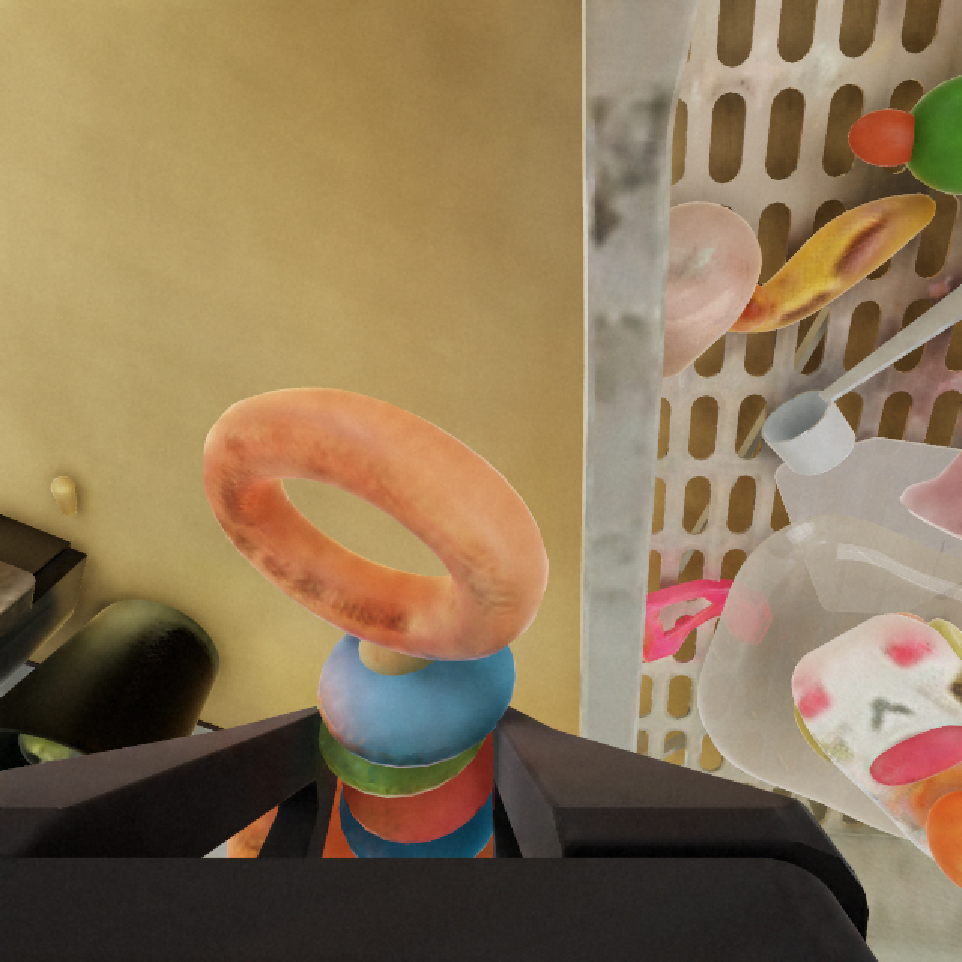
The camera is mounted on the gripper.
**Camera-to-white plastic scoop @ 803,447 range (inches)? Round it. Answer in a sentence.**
From the viewpoint of this photo, the white plastic scoop @ 803,447 is 8 in away.

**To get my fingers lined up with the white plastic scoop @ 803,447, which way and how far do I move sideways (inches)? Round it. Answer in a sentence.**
The off-center distance of the white plastic scoop @ 803,447 from the gripper centerline is 4 in right.

